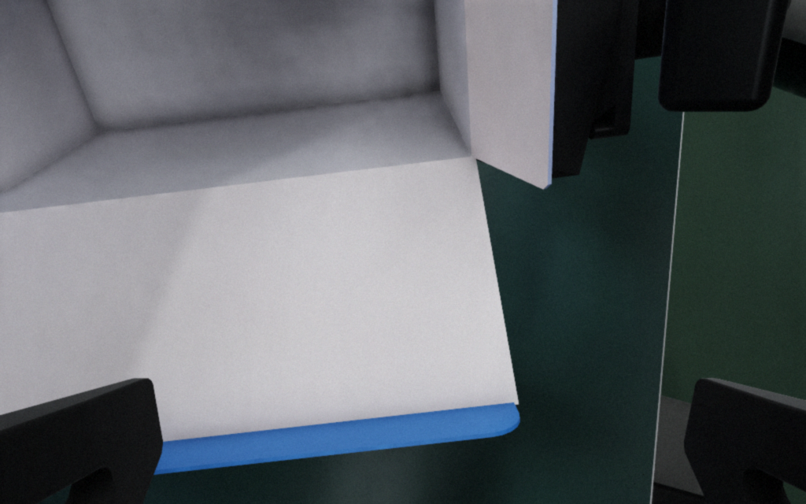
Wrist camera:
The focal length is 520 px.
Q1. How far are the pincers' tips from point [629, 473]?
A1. roughly 12.2 inches

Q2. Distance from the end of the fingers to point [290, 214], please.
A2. roughly 4.0 inches

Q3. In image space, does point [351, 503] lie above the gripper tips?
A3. no

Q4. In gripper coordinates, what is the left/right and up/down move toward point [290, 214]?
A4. 1.6 inches to the left, then 0.4 inches up

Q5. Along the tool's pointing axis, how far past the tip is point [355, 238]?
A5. roughly 3.4 inches

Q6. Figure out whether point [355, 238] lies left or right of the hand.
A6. left

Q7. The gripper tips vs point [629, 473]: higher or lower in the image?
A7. higher

